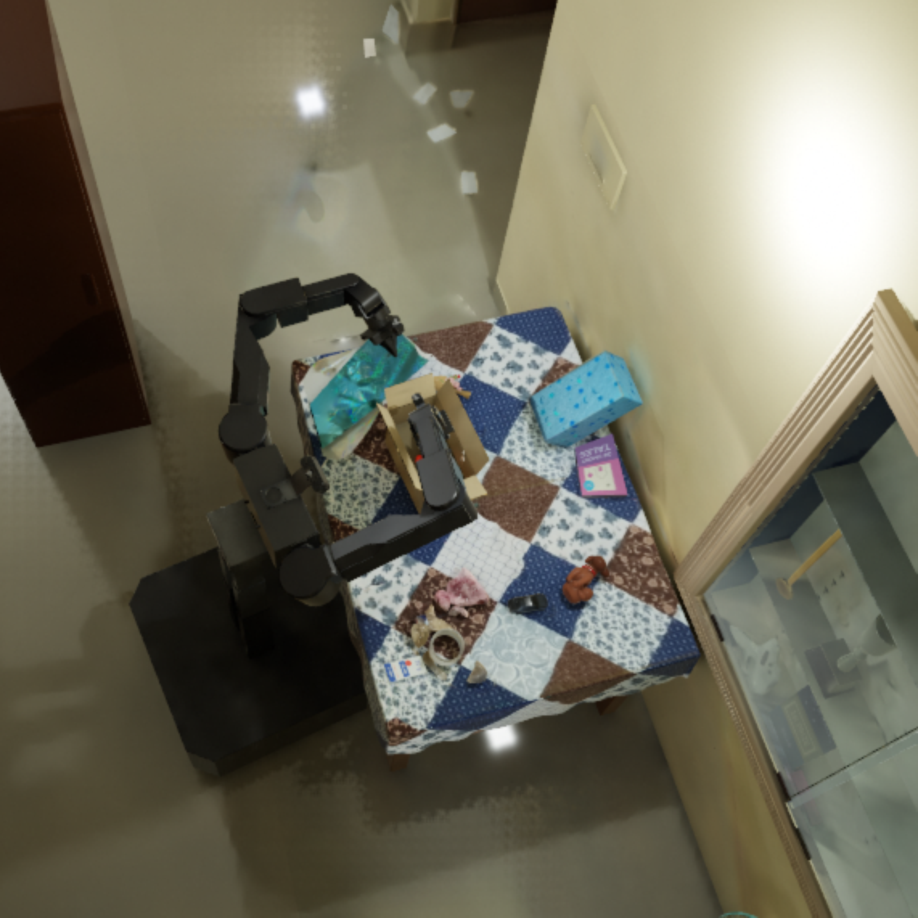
Looking through the camera, the brown dog figurine near (574, 586) is about 2.97 m away.
The length of the blue gift box near (595, 404) is about 0.29 m.
From the image, the width of the blue gift box near (595, 404) is estimated at 0.18 m.
